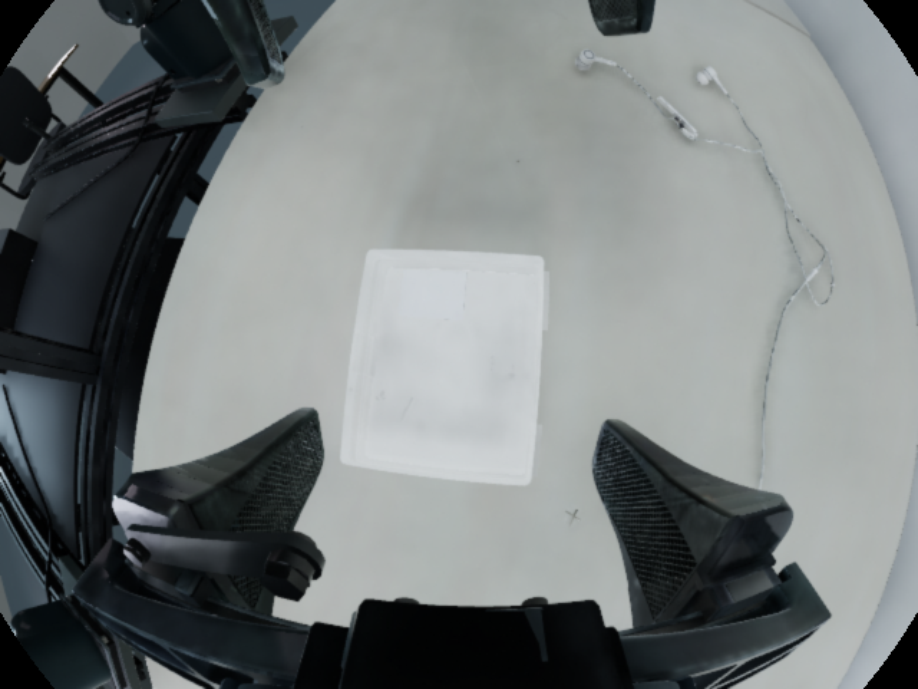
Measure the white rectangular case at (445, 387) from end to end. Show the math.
Physical span ≈ 10.6 cm
Edge pixels: (438, 477), (456, 251)
Span in pixels = √((456 − 438)² + (477 − 251)²) = 227 px
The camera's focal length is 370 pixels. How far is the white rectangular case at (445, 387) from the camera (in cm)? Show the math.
Depth = focal length × physical span ÷ span in pixels = 370 × 10.6 ÷ 227 = 17.3 cm
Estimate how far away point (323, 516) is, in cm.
18.2
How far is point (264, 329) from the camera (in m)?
0.206
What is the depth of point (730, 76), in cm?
21.8
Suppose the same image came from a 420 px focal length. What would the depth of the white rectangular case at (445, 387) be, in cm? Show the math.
Depth = focal length × physical span ÷ span in pixels = 420 × 10.6 ÷ 227 = 19.6 cm
